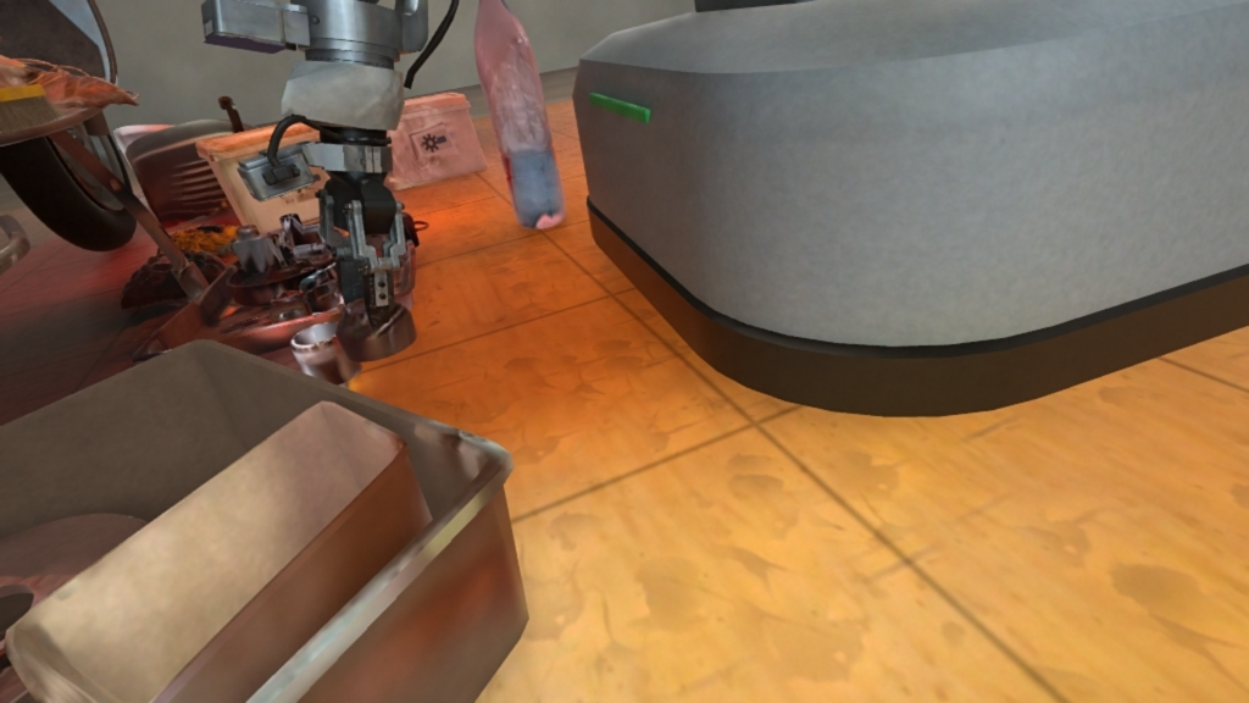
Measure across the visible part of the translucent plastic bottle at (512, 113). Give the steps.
Physical size ~ 7.9 cm
Opposite edges: (490, 119), (545, 106)
Size in the image = sqrt((545 - 490)**2 + (119 - 106)**2) = 57 px
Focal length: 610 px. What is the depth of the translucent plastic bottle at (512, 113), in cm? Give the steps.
Distance = focal length * physical size / size in the image = 610 * 7.9 / 57 = 84.5 cm
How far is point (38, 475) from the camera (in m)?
0.377
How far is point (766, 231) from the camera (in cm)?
34.9
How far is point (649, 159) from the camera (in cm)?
45.1
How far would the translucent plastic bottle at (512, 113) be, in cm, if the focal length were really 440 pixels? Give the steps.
Distance = focal length * physical size / size in the image = 440 * 7.9 / 57 = 61.0 cm
